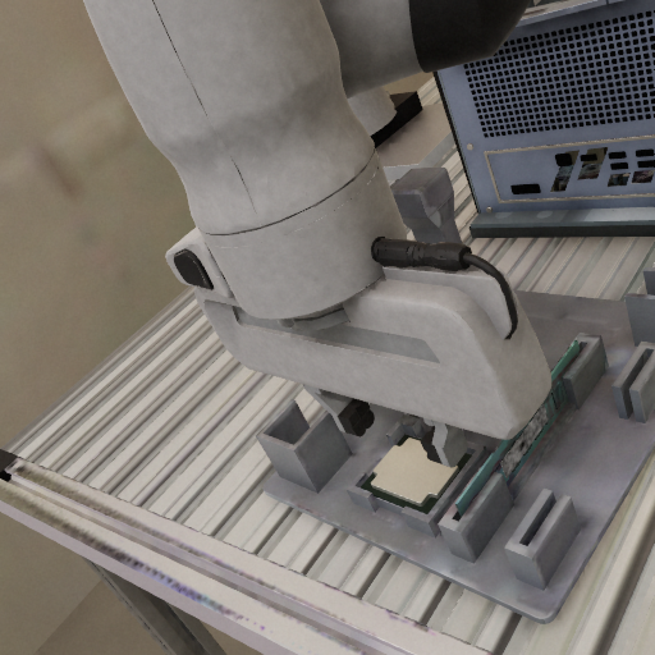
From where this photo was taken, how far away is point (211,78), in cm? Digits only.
26.1
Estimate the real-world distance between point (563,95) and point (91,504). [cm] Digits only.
47.0
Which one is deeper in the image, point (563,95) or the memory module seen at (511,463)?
point (563,95)
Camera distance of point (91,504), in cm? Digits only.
55.2
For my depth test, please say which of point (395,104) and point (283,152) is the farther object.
point (395,104)
